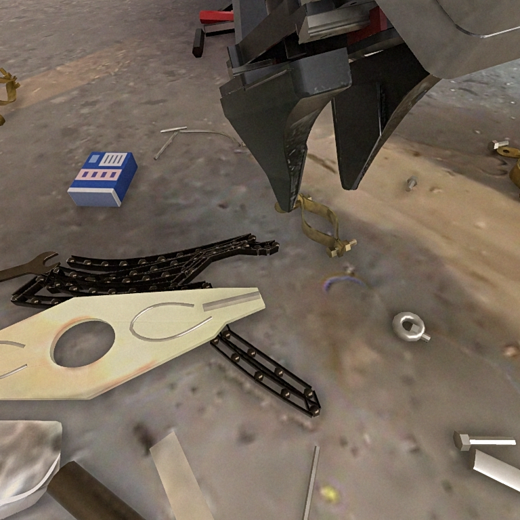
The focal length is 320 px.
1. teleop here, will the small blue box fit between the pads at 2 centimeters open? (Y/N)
N
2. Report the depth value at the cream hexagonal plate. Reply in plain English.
Roughly 19.8 centimeters from the viewpoint.
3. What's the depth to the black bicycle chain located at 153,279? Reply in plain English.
It's about 22.8 centimeters away.
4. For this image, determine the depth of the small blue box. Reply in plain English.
It's about 28.4 centimeters away.
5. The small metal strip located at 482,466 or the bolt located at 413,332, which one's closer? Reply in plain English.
I'd say the small metal strip.
